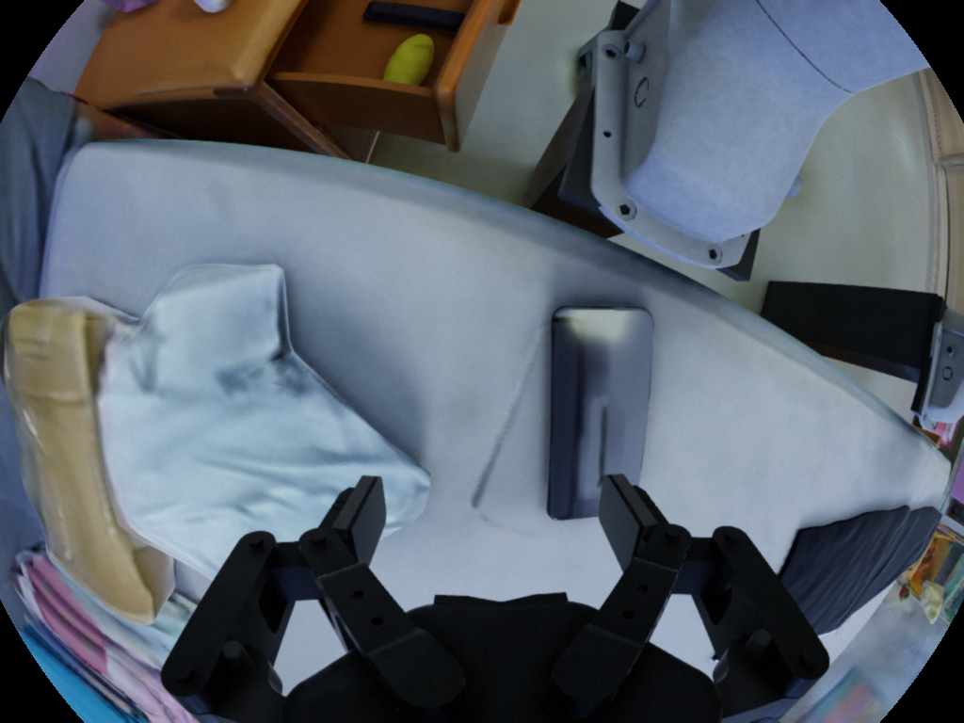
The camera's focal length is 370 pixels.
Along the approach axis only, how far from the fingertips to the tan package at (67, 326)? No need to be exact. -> Still 0.03 m.
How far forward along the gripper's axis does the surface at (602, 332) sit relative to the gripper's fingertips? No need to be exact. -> Roughly 0.12 m ahead of the tips.
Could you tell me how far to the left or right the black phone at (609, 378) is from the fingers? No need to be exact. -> Best guess: 0.09 m right.
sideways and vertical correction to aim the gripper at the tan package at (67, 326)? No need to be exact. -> Shift 0.33 m left and 0.07 m up.
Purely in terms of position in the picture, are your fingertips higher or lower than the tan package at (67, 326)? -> In the picture, the fingertips appear lower than the tan package at (67, 326).
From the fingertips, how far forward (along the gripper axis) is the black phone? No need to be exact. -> 0.12 m in the pointing direction.
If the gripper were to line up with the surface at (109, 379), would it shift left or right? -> For the surface at (109, 379), it's left.
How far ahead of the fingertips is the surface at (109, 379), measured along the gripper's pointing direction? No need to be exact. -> Around 0.05 m to go.
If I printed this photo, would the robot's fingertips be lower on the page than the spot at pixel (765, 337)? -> Yes.
